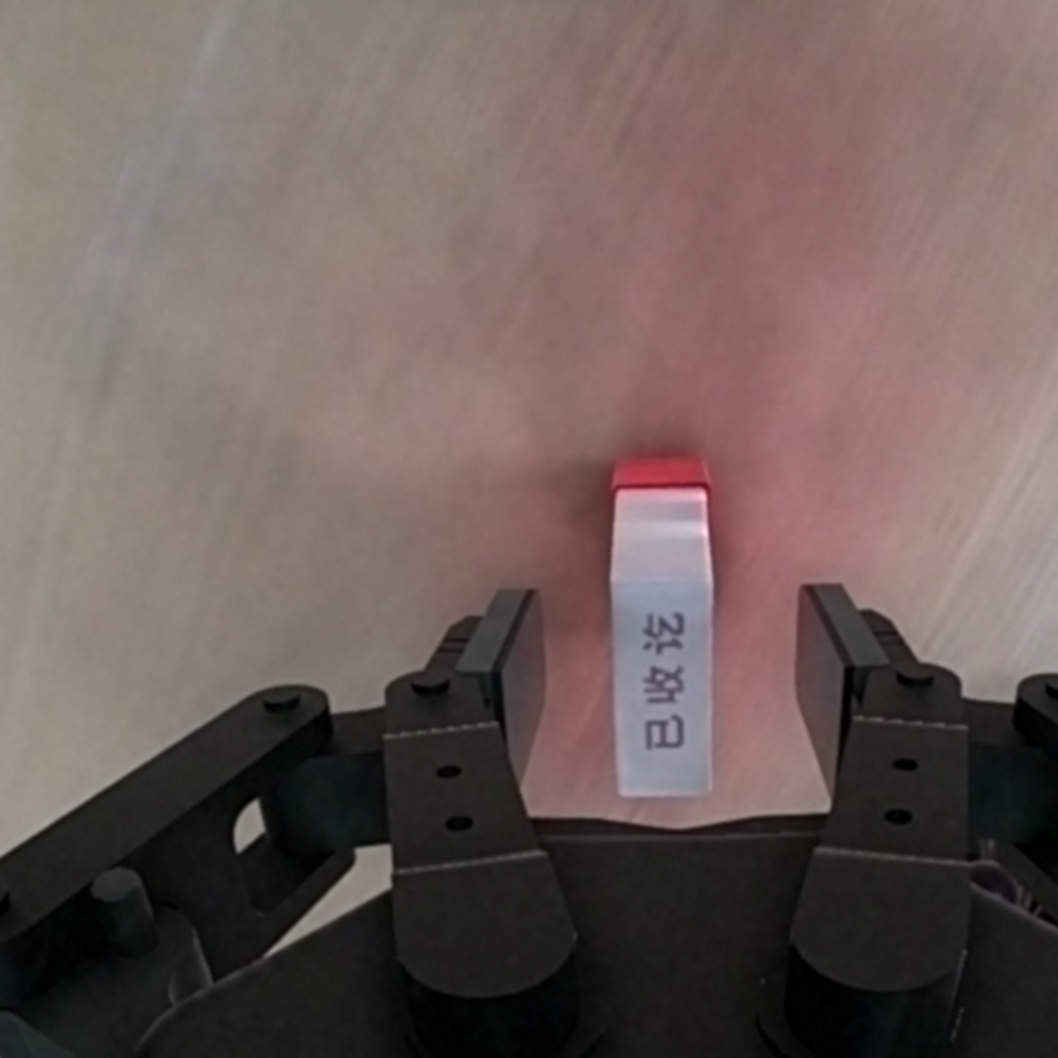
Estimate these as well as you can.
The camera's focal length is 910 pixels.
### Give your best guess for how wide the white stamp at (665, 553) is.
0.013m

